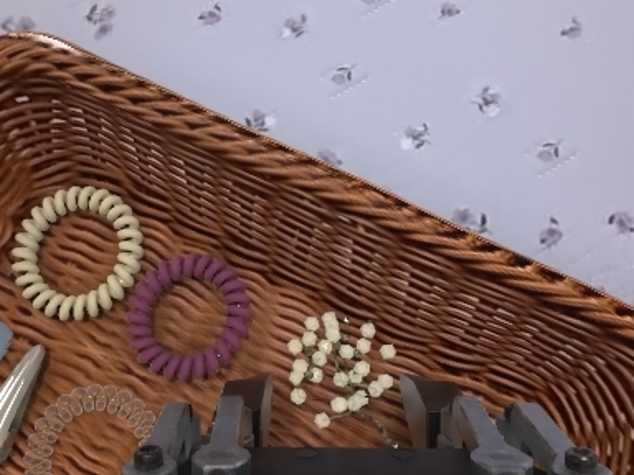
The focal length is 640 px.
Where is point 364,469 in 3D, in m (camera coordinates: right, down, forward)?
(0.009, 0.047, 0.130)

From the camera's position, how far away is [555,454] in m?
0.123

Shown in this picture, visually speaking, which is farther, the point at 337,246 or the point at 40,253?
the point at 40,253

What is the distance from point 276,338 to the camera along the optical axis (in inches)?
10.14

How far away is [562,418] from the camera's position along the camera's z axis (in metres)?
0.245

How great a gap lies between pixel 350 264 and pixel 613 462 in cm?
11.1

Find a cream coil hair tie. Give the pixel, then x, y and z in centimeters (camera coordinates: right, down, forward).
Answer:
(103, 291), at (-8.5, 2.1, 25.2)

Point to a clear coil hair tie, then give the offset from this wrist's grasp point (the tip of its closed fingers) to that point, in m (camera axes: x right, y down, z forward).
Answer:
(35, 460), offset (-0.112, 0.033, 0.002)

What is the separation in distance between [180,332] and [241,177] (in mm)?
72

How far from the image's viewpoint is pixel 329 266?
0.245 meters

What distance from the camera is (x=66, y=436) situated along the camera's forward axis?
0.246m

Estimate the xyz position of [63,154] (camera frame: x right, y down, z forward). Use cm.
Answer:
(-10.8, -3.6, 26.8)

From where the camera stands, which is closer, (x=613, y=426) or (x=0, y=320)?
(x=613, y=426)

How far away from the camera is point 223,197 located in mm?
244

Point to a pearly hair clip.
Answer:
(5, 424)

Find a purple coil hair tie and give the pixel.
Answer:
(170, 365)

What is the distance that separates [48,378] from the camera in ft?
0.827

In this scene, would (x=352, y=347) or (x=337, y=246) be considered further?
(x=352, y=347)

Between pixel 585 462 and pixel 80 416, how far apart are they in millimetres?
197

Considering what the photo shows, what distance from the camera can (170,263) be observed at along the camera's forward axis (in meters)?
0.265

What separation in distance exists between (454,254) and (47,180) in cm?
17.4
